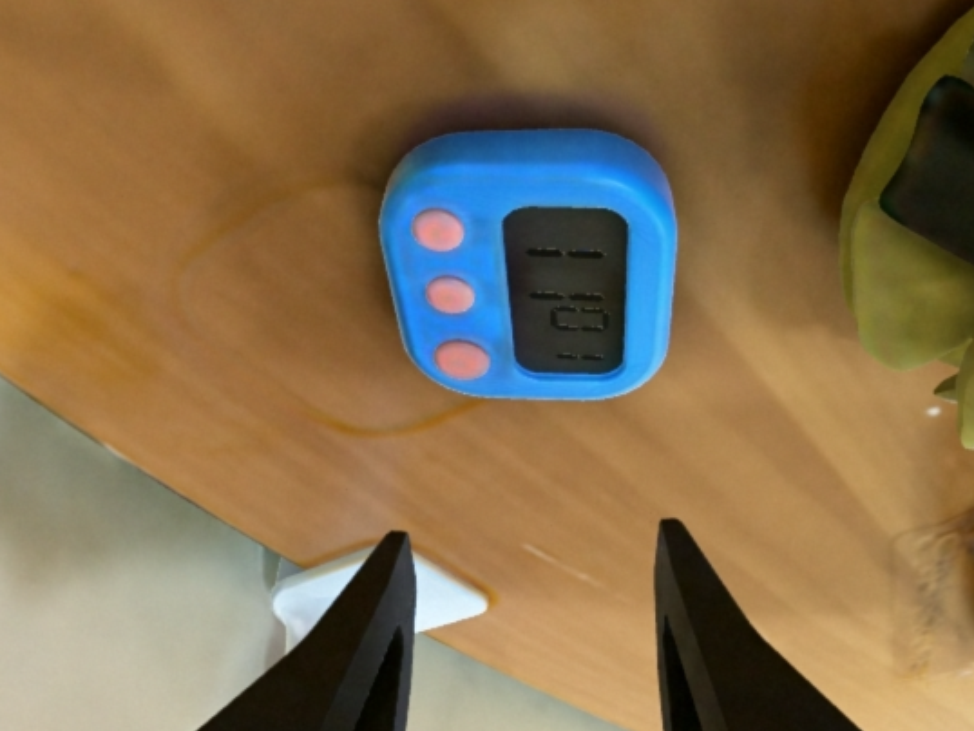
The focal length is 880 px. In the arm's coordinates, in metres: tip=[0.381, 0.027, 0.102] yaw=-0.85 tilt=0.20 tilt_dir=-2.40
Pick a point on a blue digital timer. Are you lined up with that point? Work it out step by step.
Blue digital timer: at (560, 228)
Going straight down, the gripper lands at: (538, 273)
Error right in the picture ~ 0.005 m
Error up in the picture ~ 0.013 m
Picture right, in the arm's axes = (cos(yaw), sin(yaw)) = (cos(-0.85), sin(-0.85)) = (0.660, -0.751)
Picture up, in the arm's axes = (-sin(yaw), cos(yaw)) = (0.751, 0.660)
Move = error right * picture right + error up * picture up = 0.005 * (0.660, -0.751) + 0.013 * (0.751, 0.660) = (0.013, 0.005) m
Target = tip + move = (0.381, 0.027) + (0.013, 0.005) = (0.394, 0.032) m
Distance to move = sqrt(0.013**2 + 0.005**2) = 0.014 m
Lined up (within 0.02 m)? 0.014 < 0.02, so yes
